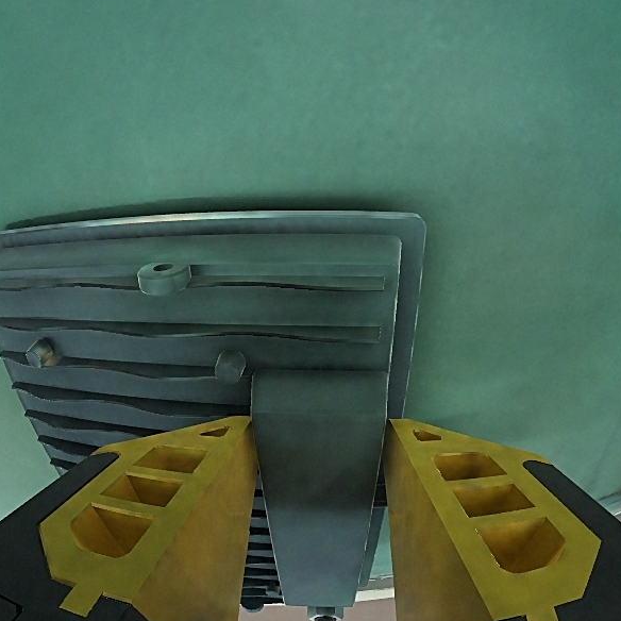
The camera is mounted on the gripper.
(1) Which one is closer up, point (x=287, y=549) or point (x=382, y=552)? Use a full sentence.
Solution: Comparing how far point (x=287, y=549) and point (x=382, y=552) are from the camera, the nearer is point (x=287, y=549).
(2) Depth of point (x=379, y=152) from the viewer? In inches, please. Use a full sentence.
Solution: The distance from the camera to point (x=379, y=152) is 3.5 in.
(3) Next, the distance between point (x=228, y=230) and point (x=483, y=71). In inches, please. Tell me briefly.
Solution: Straight-line distance, point (x=228, y=230) to point (x=483, y=71): 3.0 in.
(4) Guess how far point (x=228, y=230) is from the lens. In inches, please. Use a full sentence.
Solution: The scene depth at point (x=228, y=230) is 3.4 in.
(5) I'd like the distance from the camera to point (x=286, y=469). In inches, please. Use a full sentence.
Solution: Relative to the camera, point (x=286, y=469) sits at a depth of 3.4 in.
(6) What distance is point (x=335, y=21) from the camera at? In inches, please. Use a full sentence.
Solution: Looking through the camera, point (x=335, y=21) is about 2.9 in away.
